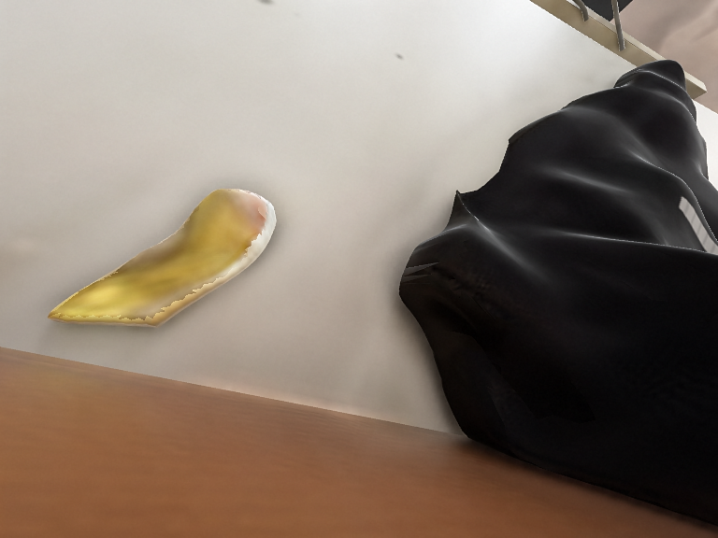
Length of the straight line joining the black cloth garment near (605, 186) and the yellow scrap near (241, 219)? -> ~0.137 m
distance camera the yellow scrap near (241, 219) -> ~0.066 m
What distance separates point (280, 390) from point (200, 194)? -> ~0.062 m
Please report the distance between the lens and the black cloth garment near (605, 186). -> ~0.097 m
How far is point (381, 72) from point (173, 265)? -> ~0.117 m
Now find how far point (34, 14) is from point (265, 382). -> ~0.131 m
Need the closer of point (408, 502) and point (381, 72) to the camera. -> Point (408, 502)
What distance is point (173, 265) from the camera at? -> ~0.065 m
